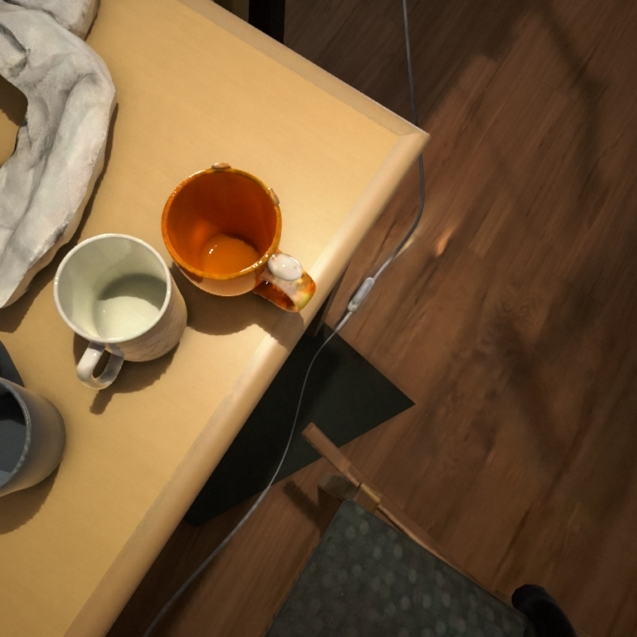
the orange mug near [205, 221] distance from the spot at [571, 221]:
1.18 m
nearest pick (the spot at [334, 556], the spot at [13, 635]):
the spot at [13, 635]
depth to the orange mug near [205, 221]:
0.48 m
